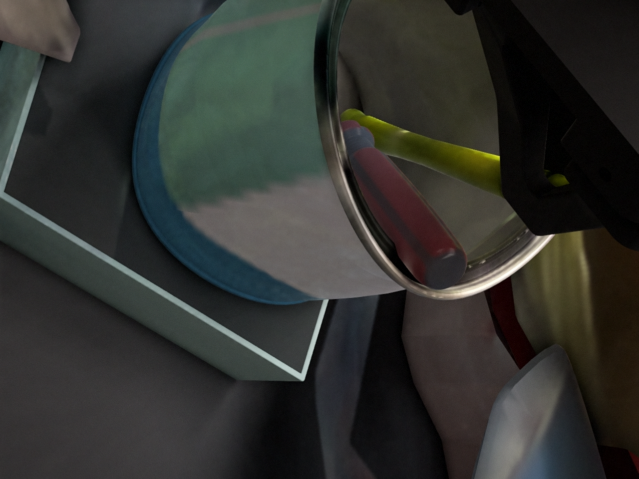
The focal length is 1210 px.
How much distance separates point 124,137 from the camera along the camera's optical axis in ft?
1.170

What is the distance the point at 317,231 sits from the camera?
0.983ft

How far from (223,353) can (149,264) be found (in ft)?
0.161

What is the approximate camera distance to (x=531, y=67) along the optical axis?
9.80 inches

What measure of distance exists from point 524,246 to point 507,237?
0.059 ft

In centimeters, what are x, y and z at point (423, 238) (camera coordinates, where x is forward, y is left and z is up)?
(28.2, -2.4, 0.0)

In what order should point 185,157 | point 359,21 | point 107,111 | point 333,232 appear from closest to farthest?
point 333,232 < point 185,157 < point 107,111 < point 359,21

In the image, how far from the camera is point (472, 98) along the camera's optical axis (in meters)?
0.367

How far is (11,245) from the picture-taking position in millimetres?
375

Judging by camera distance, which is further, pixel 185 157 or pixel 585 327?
pixel 585 327

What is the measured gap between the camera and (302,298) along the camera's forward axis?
1.186 ft

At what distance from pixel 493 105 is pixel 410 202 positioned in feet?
0.273

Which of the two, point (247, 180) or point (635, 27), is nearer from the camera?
point (635, 27)

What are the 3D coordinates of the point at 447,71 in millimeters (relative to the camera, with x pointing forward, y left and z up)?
(368, -39, 51)

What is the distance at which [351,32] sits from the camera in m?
0.385

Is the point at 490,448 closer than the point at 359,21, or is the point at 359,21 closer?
the point at 490,448

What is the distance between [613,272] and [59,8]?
0.180 metres

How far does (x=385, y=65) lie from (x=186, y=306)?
0.325 feet

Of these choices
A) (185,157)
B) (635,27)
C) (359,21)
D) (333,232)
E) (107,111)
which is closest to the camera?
(635,27)

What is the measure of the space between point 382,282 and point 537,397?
0.062 m

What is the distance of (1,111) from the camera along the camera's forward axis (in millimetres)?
356

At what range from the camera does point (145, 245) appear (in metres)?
0.358

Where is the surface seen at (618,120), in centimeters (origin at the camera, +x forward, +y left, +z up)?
(17.7, -4.4, 1.7)
